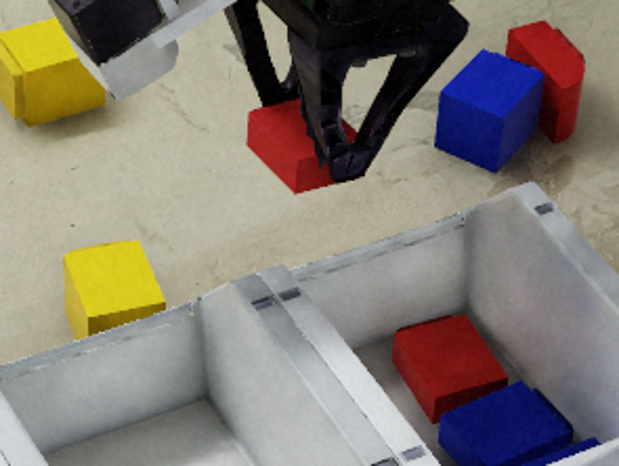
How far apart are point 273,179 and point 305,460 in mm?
211

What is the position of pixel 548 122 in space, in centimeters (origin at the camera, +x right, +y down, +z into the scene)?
(10.8, -5.0, 104.1)

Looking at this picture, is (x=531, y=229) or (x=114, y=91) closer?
(x=114, y=91)

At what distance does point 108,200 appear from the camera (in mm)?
1000

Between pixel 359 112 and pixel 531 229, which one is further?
pixel 359 112

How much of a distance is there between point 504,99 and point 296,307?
21.3 centimetres

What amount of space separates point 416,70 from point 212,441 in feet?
0.54

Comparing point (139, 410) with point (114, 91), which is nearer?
point (114, 91)

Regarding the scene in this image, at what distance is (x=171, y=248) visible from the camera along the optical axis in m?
0.98

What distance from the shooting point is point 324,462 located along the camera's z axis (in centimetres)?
81.7

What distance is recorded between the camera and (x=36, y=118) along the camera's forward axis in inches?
40.71

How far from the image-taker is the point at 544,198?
0.89 metres

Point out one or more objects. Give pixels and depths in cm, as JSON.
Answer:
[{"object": "red toy brick", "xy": [284, 150], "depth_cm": 88.2}]

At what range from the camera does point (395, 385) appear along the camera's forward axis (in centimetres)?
92.0

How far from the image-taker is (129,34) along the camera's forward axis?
80.9 cm

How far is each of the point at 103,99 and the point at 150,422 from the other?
204 millimetres

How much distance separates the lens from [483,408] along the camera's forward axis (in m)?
0.89

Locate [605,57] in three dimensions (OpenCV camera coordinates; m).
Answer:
(0.140, -0.083, 1.092)
